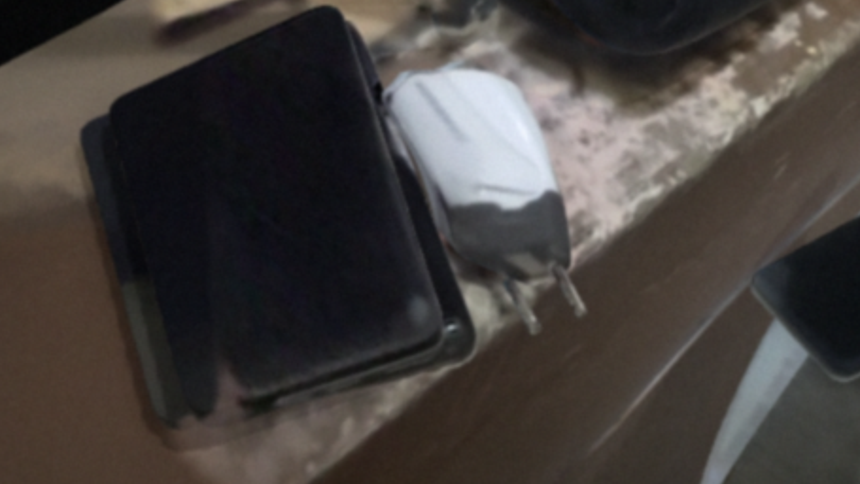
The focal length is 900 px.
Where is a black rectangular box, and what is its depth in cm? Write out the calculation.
Position in the image: (252, 148)
Opposite edges: (145, 258), (396, 175)
Span in pixels = sqrt((396 - 145)^2 + (258 - 175)^2) = 264 px
Actual span: about 9.1 cm
Depth = focal length * actual span / span in pixels = 900 * 9.1 / 264 = 31.0 cm
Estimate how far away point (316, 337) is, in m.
0.282
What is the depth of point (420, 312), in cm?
28.4
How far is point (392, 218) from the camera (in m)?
0.307
